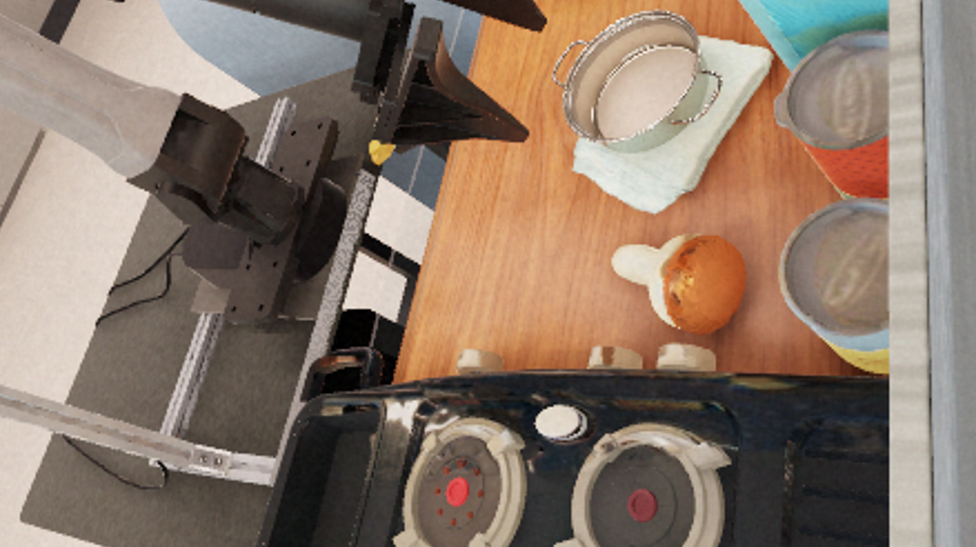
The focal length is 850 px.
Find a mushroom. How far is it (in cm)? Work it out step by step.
Position in the image: (705, 272)
Opposite edges: (653, 305), (721, 238)
Apparent size = √((721 − 653)² + (305 − 238)²) = 95 px
Physical size ≈ 5.0 cm
Distance from the camera = focal length × physical size ÷ apparent size = 850 × 5.0 ÷ 95 = 44.7 cm
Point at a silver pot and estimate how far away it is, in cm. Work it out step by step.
Position in the image: (654, 94)
Opposite edges: (566, 119), (699, 52)
Apparent size = √((699 − 566)² + (119 − 52)²) = 149 px
Physical size ≈ 9.7 cm
Distance from the camera = focal length × physical size ÷ apparent size = 850 × 9.7 ÷ 149 = 55.3 cm
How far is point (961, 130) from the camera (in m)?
0.133
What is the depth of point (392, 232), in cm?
179.7
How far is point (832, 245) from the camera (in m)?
0.395
